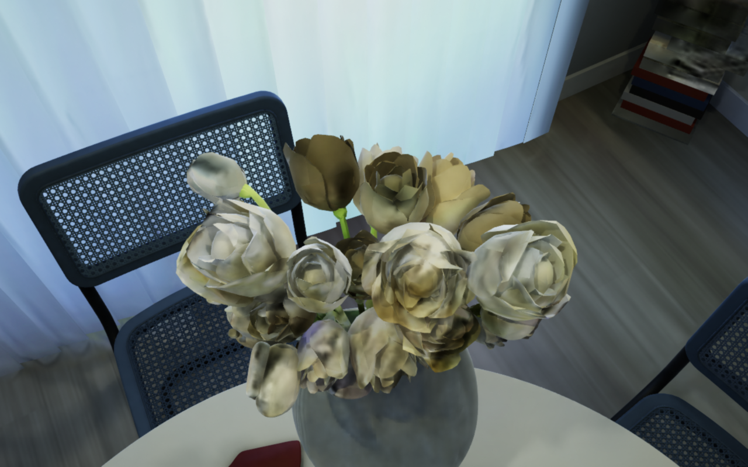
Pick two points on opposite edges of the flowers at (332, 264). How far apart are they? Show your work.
Actual size ~ 20.1 cm
Edges: (197, 293), (548, 220)
Size in the image = sqrt((548 - 197)**2 + (293 - 220)**2) = 359 px
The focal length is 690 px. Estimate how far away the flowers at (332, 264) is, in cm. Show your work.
Distance from the camera = focal length * actual size / size in the image = 690 * 20.1 / 359 = 38.6 cm
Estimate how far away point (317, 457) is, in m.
0.73
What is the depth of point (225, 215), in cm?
37.5
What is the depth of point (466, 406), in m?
0.60
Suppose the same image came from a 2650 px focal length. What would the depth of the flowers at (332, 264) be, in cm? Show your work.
Distance from the camera = focal length * actual size / size in the image = 2650 * 20.1 / 359 = 148.4 cm
